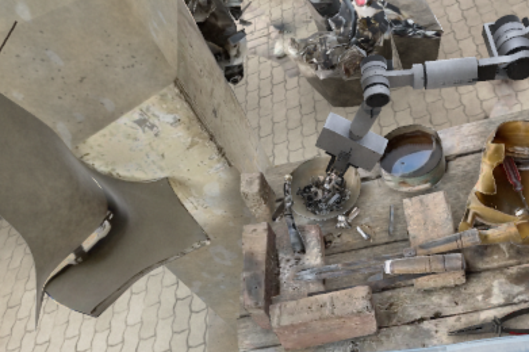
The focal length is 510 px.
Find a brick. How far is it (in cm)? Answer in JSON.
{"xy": [282, 284], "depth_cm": 111.7}
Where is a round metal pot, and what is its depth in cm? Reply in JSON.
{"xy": [417, 172], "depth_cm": 120.9}
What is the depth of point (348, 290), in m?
1.02
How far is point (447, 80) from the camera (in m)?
0.98
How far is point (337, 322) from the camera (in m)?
1.00
